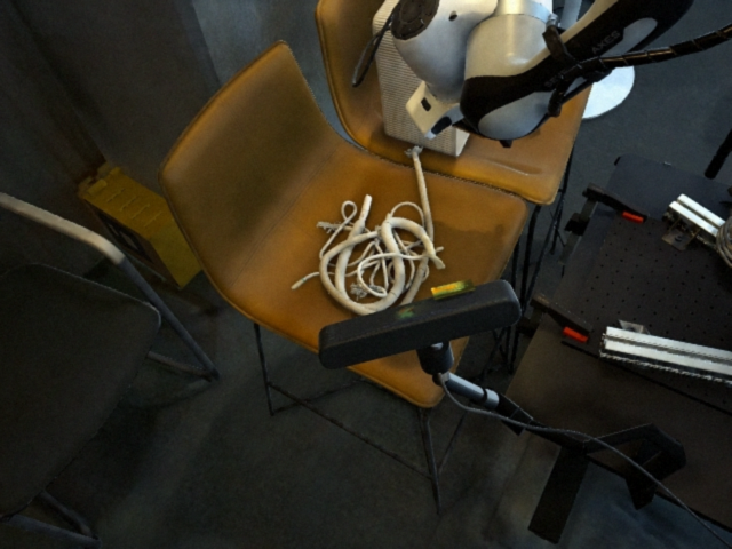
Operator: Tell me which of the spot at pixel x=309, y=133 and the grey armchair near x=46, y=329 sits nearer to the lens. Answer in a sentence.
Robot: The spot at pixel x=309, y=133 is nearer.
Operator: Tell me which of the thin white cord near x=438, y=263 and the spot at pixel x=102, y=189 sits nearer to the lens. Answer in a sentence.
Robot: The thin white cord near x=438, y=263 is nearer.
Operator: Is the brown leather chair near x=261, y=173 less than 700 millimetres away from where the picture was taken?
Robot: No.
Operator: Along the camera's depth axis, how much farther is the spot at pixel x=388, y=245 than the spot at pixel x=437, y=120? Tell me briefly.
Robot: About 262 millimetres further away.
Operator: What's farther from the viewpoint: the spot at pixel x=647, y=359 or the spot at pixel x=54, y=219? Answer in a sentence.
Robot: The spot at pixel x=54, y=219 sits farther back.
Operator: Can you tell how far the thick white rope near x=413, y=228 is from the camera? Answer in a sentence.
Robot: It's roughly 1076 millimetres from the lens.
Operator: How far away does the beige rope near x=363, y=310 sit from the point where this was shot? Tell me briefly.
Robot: Looks like 983 millimetres.
